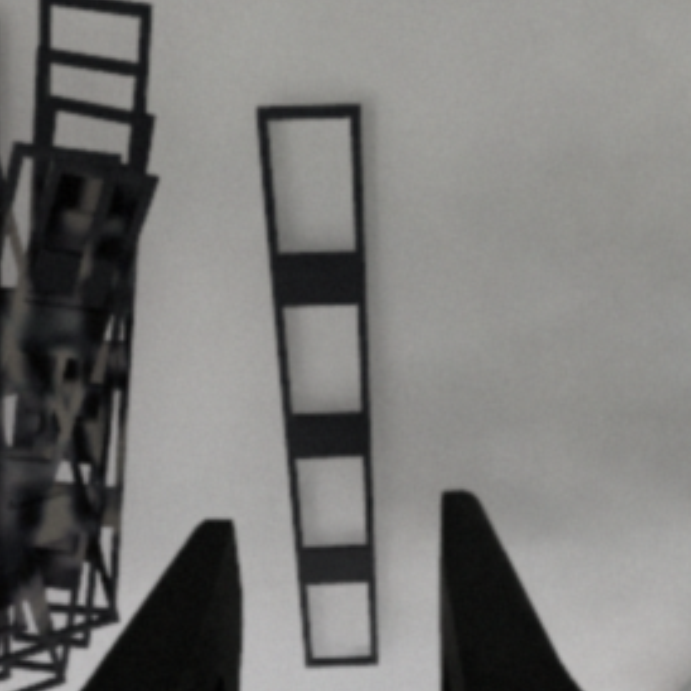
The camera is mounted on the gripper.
Out of the spot at (651, 160) and the spot at (187, 409), closest to the camera is the spot at (651, 160).
Between the spot at (286, 54) and the spot at (39, 399), the one more in the foreground is the spot at (286, 54).
In this photo, of the spot at (503, 397) and the spot at (296, 134), the more distant one is the spot at (503, 397).
Measured from the camera, the black window strip at pixel (349, 273) is 0.143 m away.
From the viewpoint of this photo, the spot at (208, 99) is 0.132 m away.
